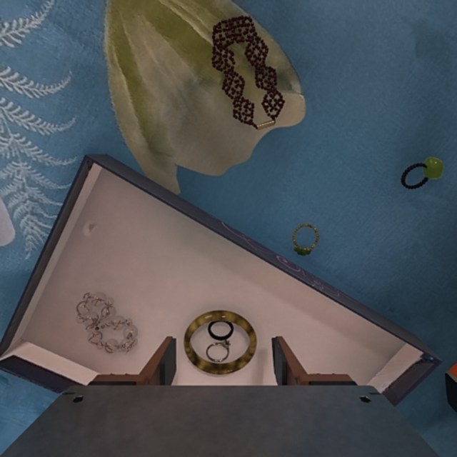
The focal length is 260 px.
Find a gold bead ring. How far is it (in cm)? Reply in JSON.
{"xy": [308, 250], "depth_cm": 20.5}
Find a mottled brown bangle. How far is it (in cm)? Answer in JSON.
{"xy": [245, 325], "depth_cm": 22.1}
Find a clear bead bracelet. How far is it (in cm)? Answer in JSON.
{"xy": [96, 300], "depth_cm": 21.1}
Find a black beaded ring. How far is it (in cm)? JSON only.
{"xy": [432, 171], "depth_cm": 18.7}
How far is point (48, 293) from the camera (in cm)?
22.3
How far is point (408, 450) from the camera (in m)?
0.09
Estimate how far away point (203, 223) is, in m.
0.17
